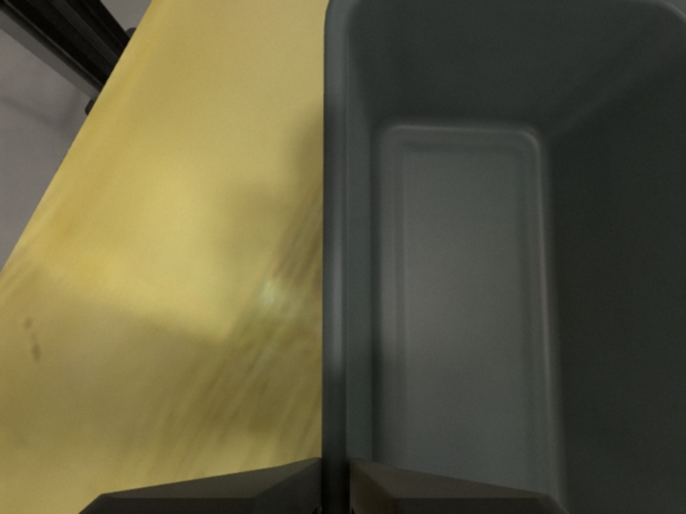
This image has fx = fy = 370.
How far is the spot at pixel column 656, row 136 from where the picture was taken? roughly 13.1 cm
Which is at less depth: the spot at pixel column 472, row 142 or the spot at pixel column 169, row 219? the spot at pixel column 472, row 142
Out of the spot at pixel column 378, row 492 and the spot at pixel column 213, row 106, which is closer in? the spot at pixel column 378, row 492
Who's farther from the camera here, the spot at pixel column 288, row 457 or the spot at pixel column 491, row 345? the spot at pixel column 288, row 457
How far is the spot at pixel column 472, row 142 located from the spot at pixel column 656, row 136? roughly 6.7 cm
